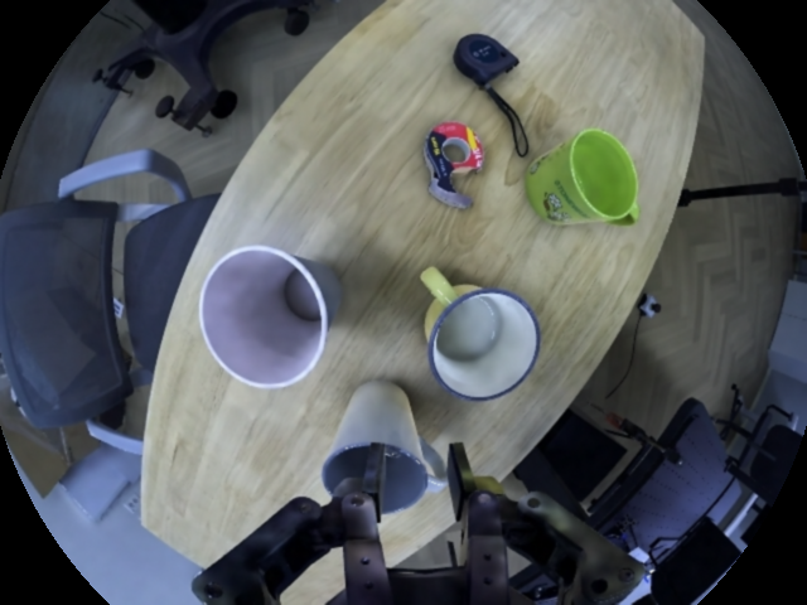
whats the distance gripper tips -> the tape dispenser located at 453,129
(Unit: cm)
29 cm
What depth does the camera see the dark blue tape measure located at 489,64 at (cm)?
23 cm
Camera view: the dark blue tape measure located at 489,64 left or right of the gripper?
Right
Relative distance to fingertips: is the yellow cup located at 499,333 or the green cup located at 602,169 closer?
The yellow cup
Determine if the end effector, advanced 7.3 cm along its pointing direction, would still be short of the spot at pixel 448,262. Return a boolean.
True
